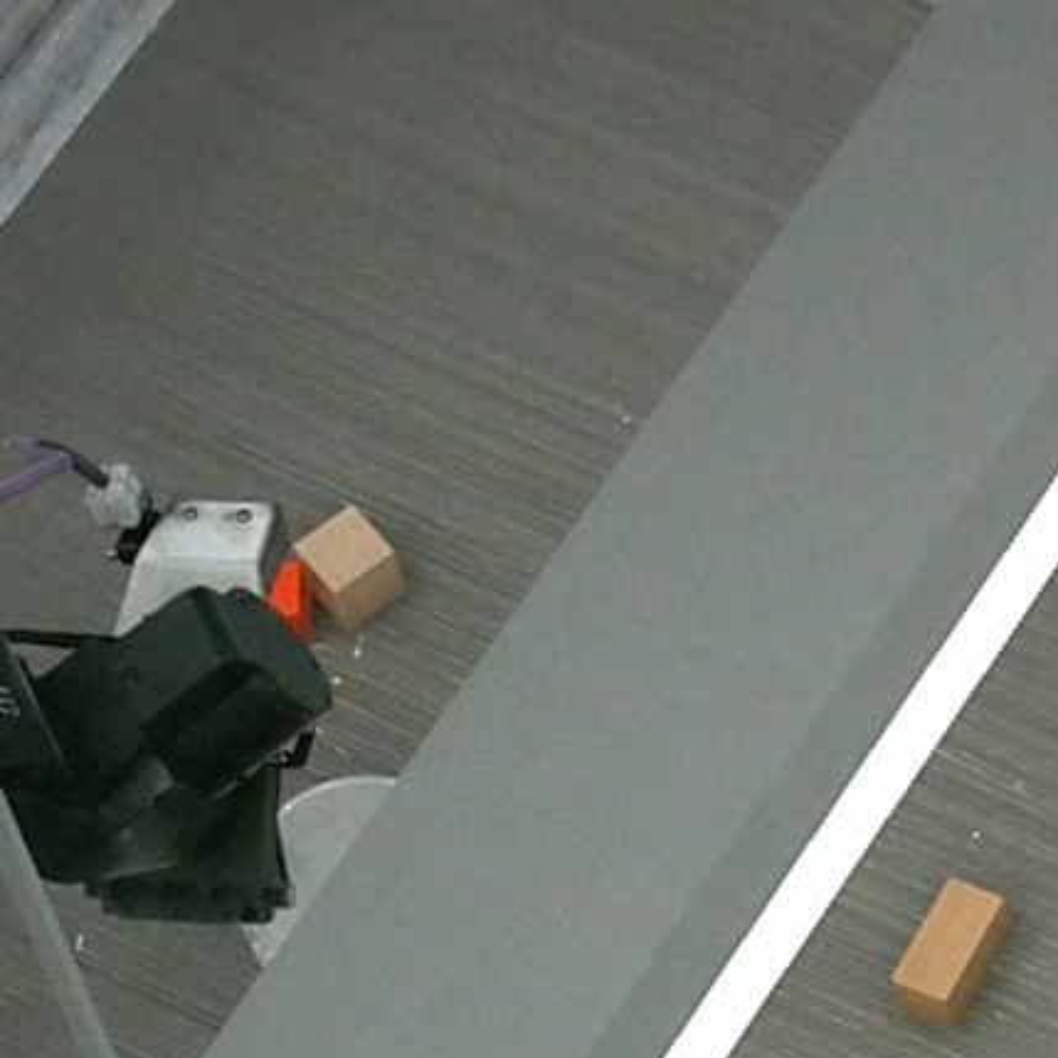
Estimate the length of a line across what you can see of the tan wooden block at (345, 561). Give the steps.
Physical size ≈ 4.1 cm
Edge pixels: (320, 526), (379, 608)
Size in the image = sqrt((379 - 320)^2 + (608 - 526)^2) = 101 px
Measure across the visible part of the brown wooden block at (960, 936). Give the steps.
Physical size ≈ 5.5 cm
Edge pixels: (916, 1015), (986, 893)
Size in the image = sqrt((986 - 916)^2 + (1015 - 893)^2) = 141 px
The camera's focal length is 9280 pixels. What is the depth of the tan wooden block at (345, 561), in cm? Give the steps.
Depth = focal length * physical size / size in the image = 9280 * 4.1 / 101 = 376.7 cm
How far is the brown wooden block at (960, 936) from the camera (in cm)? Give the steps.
Depth = focal length * physical size / size in the image = 9280 * 5.5 / 141 = 362.0 cm
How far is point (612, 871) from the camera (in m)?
1.463
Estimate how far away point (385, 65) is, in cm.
383.9
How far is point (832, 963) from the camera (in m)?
3.607
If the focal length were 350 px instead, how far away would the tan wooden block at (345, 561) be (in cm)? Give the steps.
Depth = focal length * physical size / size in the image = 350 * 4.1 / 101 = 14.2 cm
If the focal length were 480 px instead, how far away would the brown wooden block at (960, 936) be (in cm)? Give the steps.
Depth = focal length * physical size / size in the image = 480 * 5.5 / 141 = 18.7 cm
